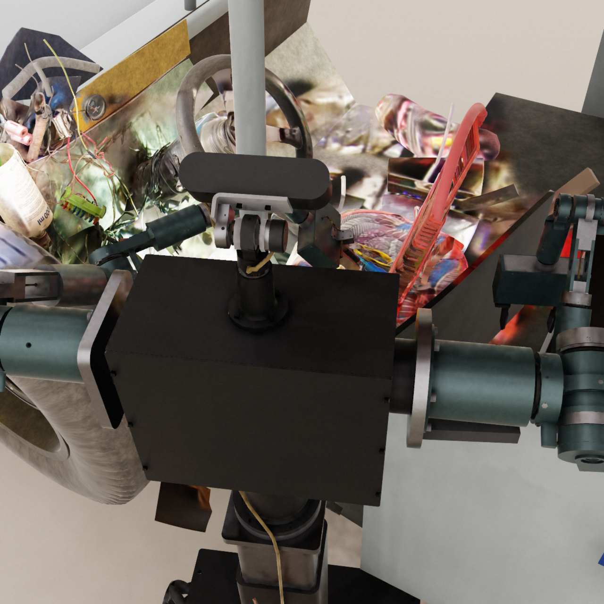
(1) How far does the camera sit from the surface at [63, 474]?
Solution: 5.3 feet
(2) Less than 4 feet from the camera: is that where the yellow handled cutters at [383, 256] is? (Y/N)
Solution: N
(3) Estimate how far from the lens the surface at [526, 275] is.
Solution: 4.2 feet
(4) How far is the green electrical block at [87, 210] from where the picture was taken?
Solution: 5.1 feet
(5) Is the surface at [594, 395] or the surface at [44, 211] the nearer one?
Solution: the surface at [594, 395]
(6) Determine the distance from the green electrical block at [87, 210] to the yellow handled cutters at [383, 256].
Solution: 2.2 feet
